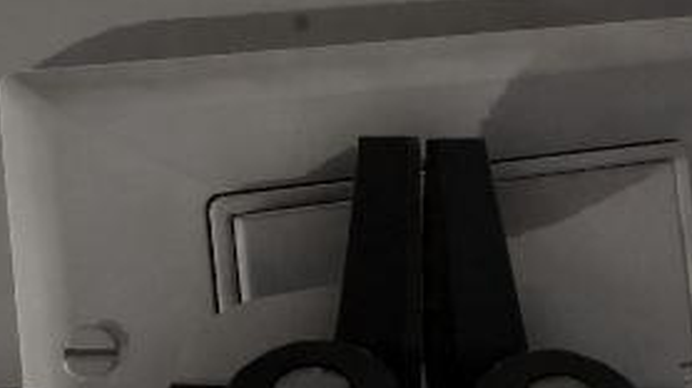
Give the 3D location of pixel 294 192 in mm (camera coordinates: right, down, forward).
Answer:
(-6, 0, 105)

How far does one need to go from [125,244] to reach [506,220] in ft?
0.158

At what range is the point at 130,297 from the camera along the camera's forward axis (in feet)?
0.341

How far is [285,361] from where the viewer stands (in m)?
0.058

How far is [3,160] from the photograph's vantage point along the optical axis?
108 millimetres

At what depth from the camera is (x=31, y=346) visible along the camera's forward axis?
104 mm

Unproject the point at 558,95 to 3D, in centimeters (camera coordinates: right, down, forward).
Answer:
(3.0, -1.4, 11.2)

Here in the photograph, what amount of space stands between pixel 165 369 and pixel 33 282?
19mm

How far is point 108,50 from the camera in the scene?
110 millimetres

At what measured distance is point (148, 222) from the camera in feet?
0.340

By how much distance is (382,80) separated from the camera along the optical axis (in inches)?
4.24

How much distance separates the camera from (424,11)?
4.56 inches

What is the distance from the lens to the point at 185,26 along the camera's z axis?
11.1 cm

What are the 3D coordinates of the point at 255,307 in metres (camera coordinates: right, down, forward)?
(-0.008, 0.009, 0.073)
